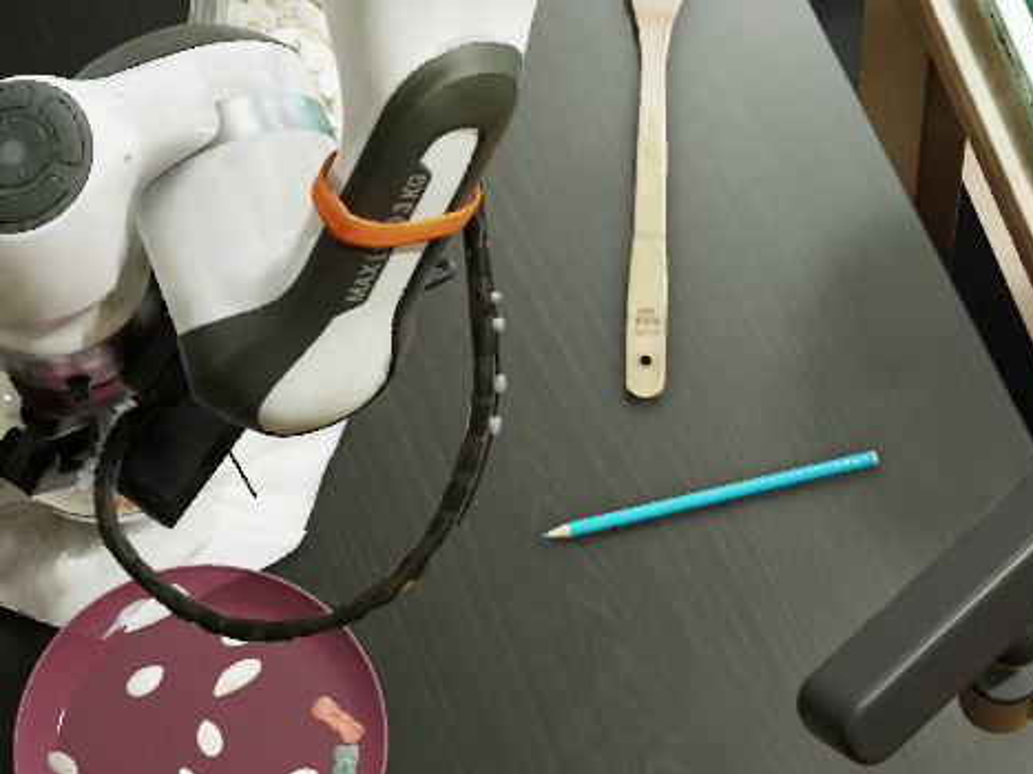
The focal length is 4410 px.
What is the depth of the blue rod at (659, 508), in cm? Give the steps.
Real span: about 17.5 cm
Endpoints: (542, 536), (875, 457)
Span in the image = sqrt((875 - 542)^2 + (536 - 457)^2) = 342 px
Distance = focal length * real span / span in the image = 4410 * 17.5 / 342 = 225.7 cm
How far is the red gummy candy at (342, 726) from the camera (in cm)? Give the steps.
Real span: about 2.9 cm
Endpoints: (315, 703), (358, 739)
Span in the image = sqrt((358 - 315)^2 + (739 - 703)^2) = 56 px
Distance = focal length * real span / span in the image = 4410 * 2.9 / 56 = 228.4 cm
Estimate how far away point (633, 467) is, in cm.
225.7
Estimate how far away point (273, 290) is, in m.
1.87
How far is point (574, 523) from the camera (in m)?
2.24
